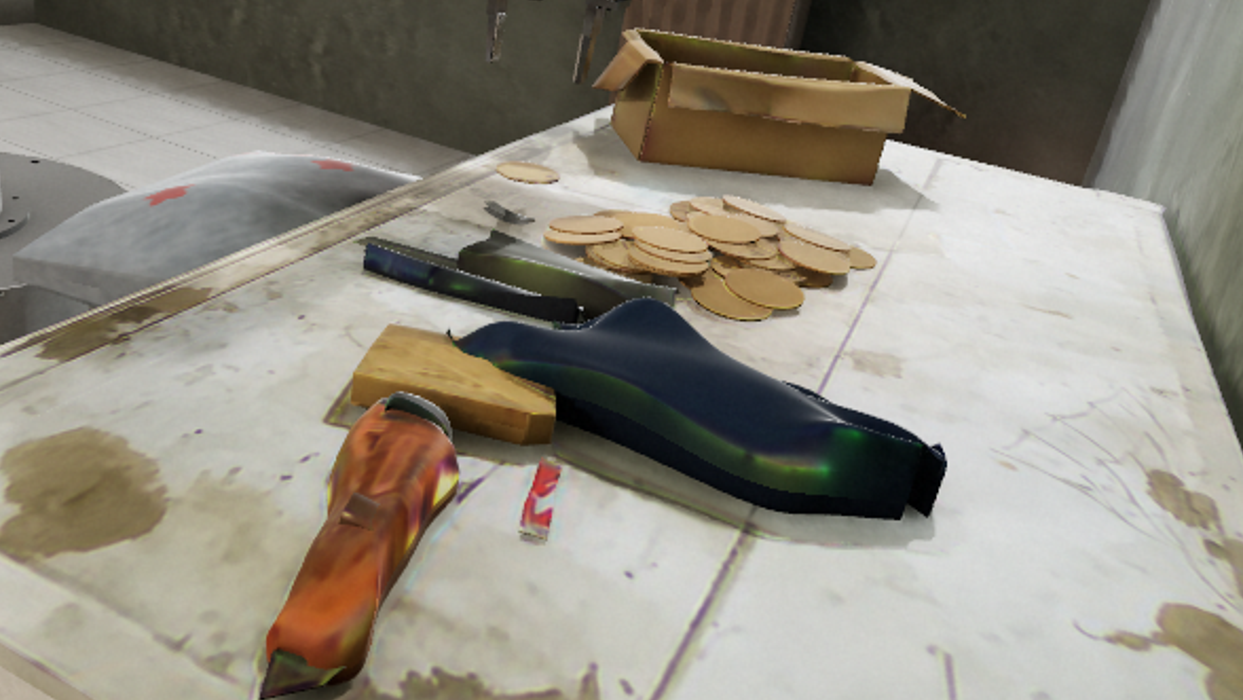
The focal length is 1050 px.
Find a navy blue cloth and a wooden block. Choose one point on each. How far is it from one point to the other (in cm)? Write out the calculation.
Navy blue cloth: at (669, 402), depth ≈ 51.3 cm
Wooden block: at (461, 385), depth ≈ 52.4 cm
Offset in the image plane ≈ 10.2 cm
Depth offset = 52.4 - 51.3 = 1.1 cm
Distance = √(offset in the image plane² + depth offset²) = √(10.2² + 1.1²) = 10.3 cm
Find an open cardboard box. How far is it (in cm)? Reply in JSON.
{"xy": [791, 132], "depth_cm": 102.8}
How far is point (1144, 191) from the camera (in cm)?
148.1
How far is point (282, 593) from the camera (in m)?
0.395
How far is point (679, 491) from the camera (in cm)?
50.0
